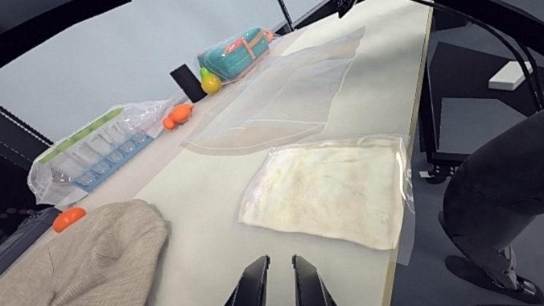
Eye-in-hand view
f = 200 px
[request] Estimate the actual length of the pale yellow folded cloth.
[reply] 0.141 metres.
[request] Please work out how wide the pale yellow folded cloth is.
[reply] 0.098 metres.
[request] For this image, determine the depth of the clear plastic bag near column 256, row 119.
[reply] 0.258 metres.
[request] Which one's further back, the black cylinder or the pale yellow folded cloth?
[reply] The black cylinder.
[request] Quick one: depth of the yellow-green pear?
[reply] 0.650 metres.
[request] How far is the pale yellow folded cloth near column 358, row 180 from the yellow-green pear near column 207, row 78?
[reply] 0.617 metres.
